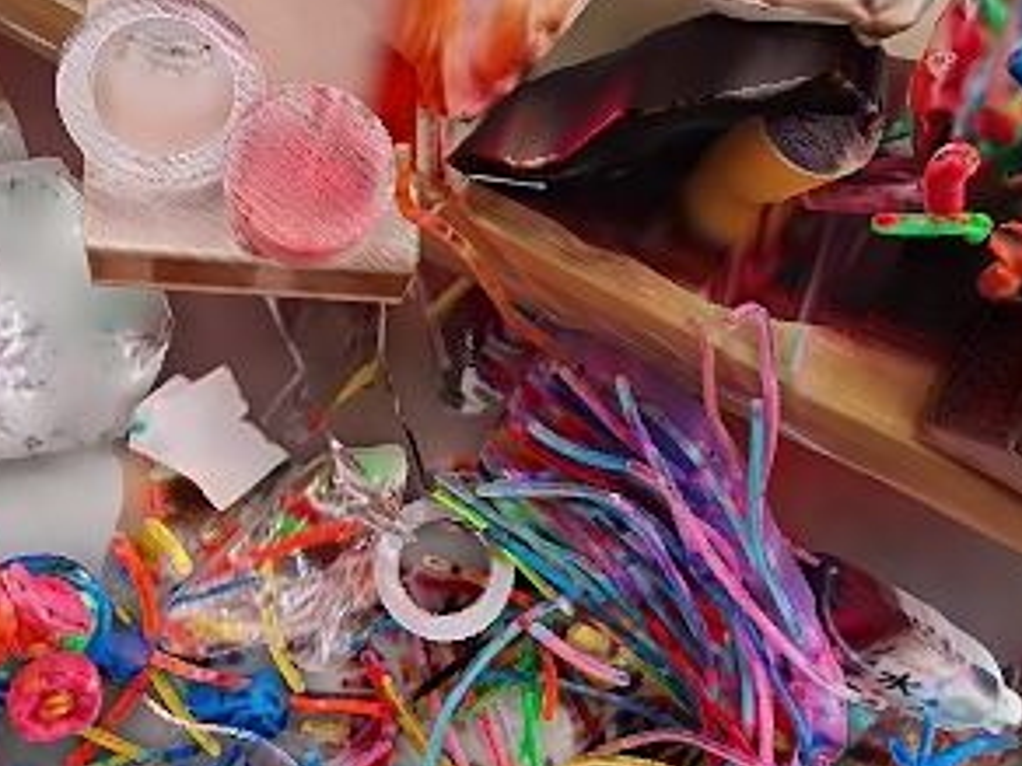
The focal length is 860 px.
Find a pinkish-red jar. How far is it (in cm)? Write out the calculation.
Pixel: (306, 155)
Edge pixels: (245, 234), (370, 108)
Apparent span = sqrt((370 - 245)^2 + (234 - 108)^2) = 177 px
True span ≈ 6.3 cm
Distance = focal length * true span / apparent span = 860 * 6.3 / 177 = 30.6 cm
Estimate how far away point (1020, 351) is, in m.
0.39
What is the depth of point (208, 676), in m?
0.46
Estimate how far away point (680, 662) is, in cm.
46.4
